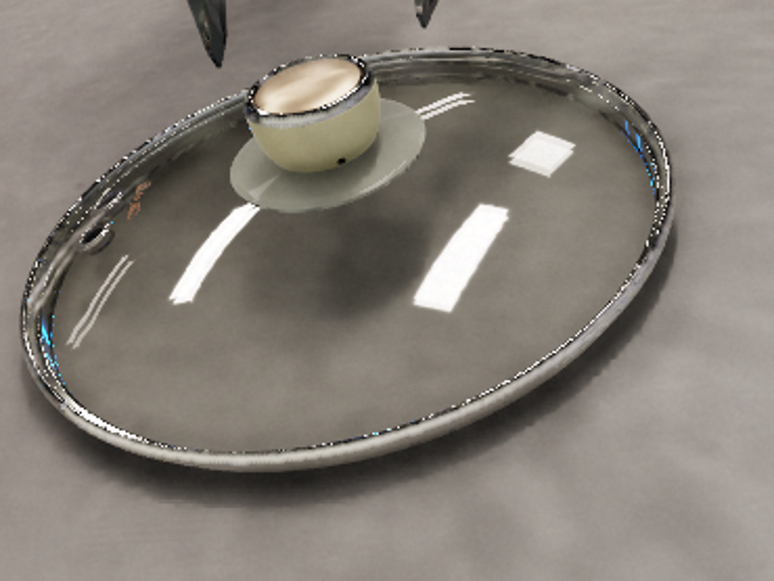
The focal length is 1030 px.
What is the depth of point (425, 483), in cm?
27.2
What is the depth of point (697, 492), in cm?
25.1
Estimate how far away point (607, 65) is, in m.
0.44
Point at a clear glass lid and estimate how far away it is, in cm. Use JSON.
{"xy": [429, 249], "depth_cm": 31.1}
